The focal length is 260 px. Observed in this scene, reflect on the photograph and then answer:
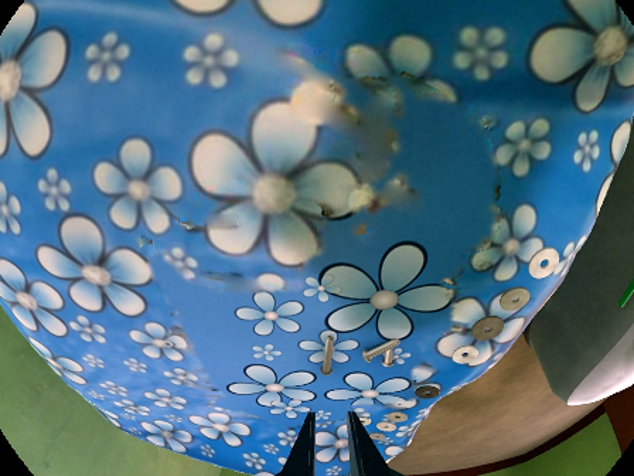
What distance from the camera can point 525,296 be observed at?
3.88 inches

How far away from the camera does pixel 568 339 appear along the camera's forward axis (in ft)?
0.70

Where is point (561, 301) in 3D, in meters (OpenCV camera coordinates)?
(0.349, 0.093, 0.245)

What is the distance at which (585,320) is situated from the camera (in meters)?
0.19

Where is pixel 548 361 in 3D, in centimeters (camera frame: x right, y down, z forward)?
(35.1, 19.2, 24.9)

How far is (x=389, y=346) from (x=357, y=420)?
75 mm

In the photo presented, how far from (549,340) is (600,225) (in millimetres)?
181

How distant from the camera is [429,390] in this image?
0.15m

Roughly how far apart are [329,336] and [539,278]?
116 millimetres

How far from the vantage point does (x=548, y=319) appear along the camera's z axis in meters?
0.26

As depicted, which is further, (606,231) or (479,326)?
(606,231)

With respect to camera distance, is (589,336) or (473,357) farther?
(589,336)

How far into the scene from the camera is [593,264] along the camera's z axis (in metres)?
0.20

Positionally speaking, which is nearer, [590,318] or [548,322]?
[590,318]

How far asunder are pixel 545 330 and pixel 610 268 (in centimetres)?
14.4

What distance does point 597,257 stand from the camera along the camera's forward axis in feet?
0.63

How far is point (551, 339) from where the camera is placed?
0.817 feet
